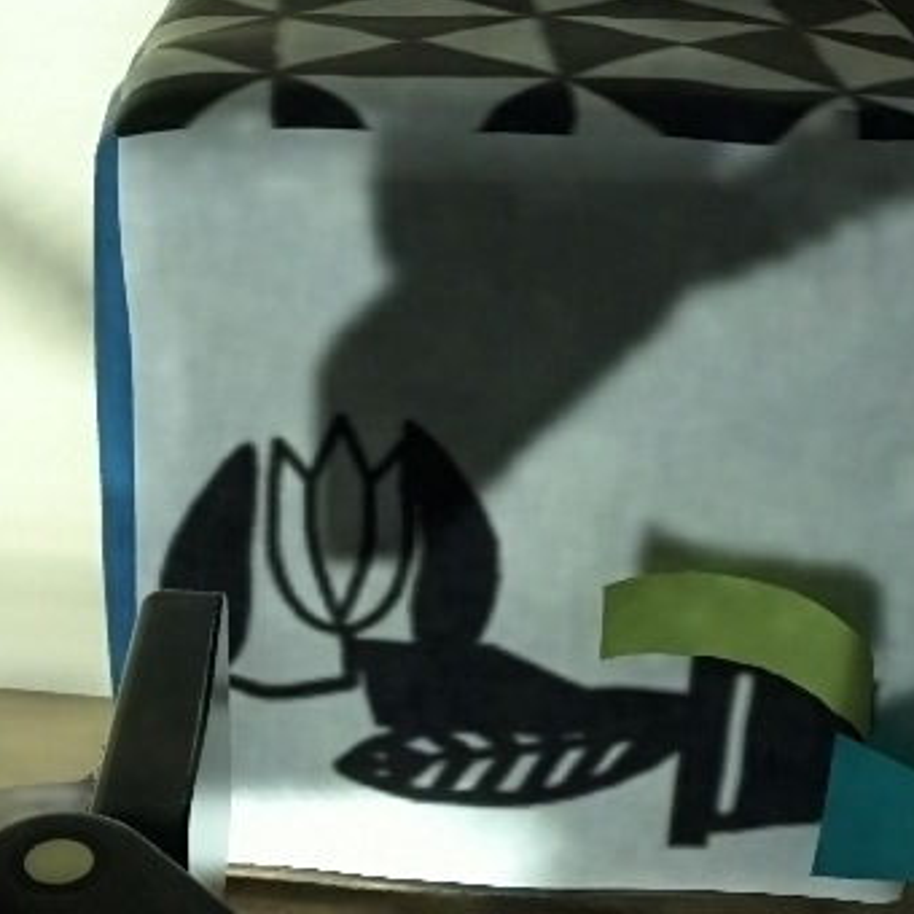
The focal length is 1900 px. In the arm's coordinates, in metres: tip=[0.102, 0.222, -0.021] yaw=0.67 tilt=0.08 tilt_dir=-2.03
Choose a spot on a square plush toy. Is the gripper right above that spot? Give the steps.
Square plush toy: at (428, 350)
Going straight down, the gripper lands at: (713, 600)
Offset right in the picture ~ -0.025 m
Offset up in the picture ~ 0.023 m
Picture right, in the arm's axes = (cos(yaw), sin(yaw)) = (cos(0.67), sin(0.67)) = (0.784, 0.621)
Picture up, in the arm's axes = (-sin(yaw), cos(yaw)) = (-0.621, 0.784)
Move = offset right * picture right + offset up * picture up = -0.025 * (0.784, 0.621) + 0.023 * (-0.621, 0.784) = (-0.034, 0.003) m
New position = tip + move = (0.102, 0.222) + (-0.034, 0.003) = (0.068, 0.225) m
Length of the move = sqrt((-0.034)**2 + 0.003**2) = 0.034 m
Lined up (within 0.02 m)? 0.034 >= 0.02, so no
